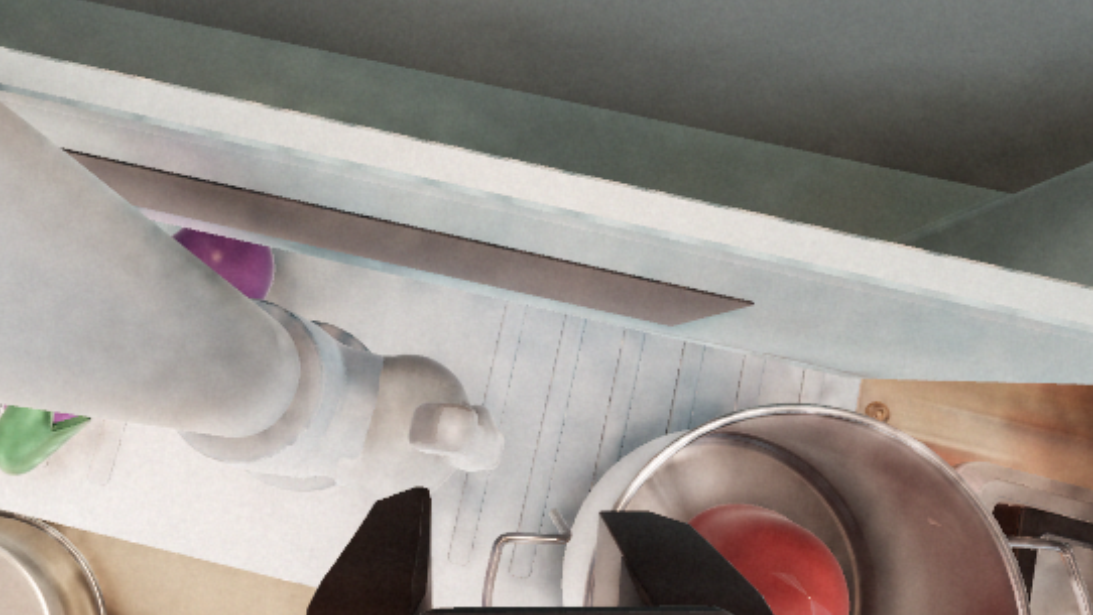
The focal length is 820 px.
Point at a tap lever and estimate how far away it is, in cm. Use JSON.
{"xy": [444, 438], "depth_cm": 14.1}
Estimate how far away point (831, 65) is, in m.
0.124
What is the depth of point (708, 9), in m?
0.117
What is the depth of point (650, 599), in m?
0.103
